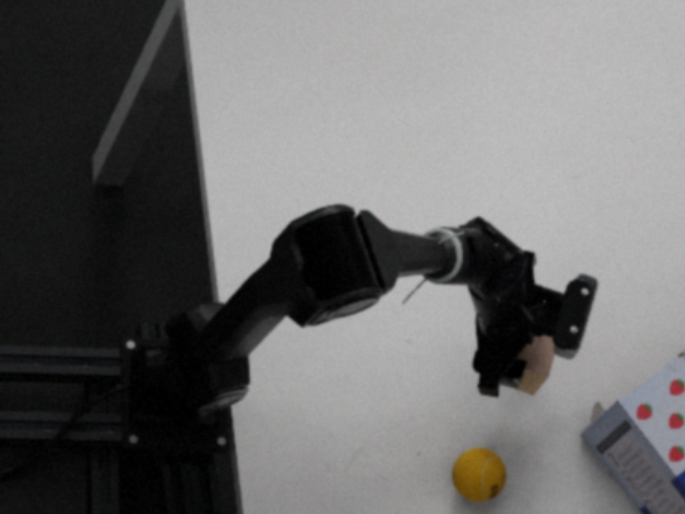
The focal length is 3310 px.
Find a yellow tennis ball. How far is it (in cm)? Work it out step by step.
Position in the image: (473, 465)
Opposite edges: (452, 474), (506, 474)
Apparent size = 506 - 452 = 54 px
Physical size ≈ 5.7 cm
Depth = focal length × physical size / apparent size = 3310 × 5.7 / 54 = 349.4 cm
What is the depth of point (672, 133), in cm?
377.2
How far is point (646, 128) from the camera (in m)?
3.76
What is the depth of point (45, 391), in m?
3.54
